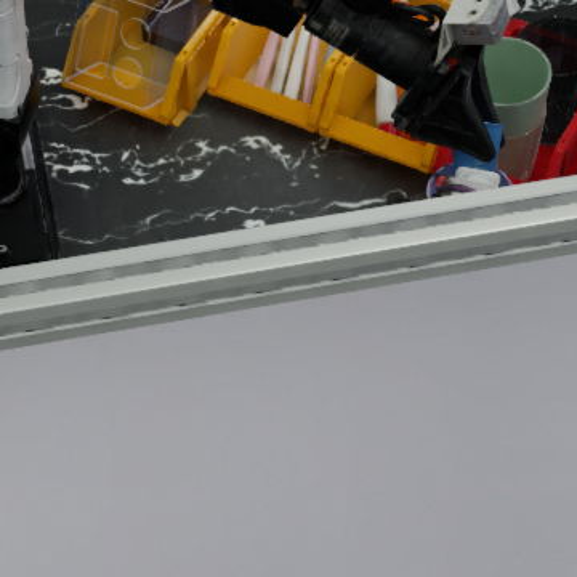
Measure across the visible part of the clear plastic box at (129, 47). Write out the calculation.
True size ≈ 10.1 cm
Opposite edges: (72, 36), (176, 56)
Size in pixels = √((176 - 72)² + (56 - 36)²) = 106 px
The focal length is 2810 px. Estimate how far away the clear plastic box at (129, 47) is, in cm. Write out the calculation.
Distance from the camera = focal length · true size / size in pixels = 2810 · 10.1 / 106 = 267.7 cm
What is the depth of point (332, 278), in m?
1.445
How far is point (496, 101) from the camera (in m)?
2.715
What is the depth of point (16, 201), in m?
2.685
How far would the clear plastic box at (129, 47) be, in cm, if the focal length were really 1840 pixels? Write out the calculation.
Distance from the camera = focal length · true size / size in pixels = 1840 · 10.1 / 106 = 175.3 cm
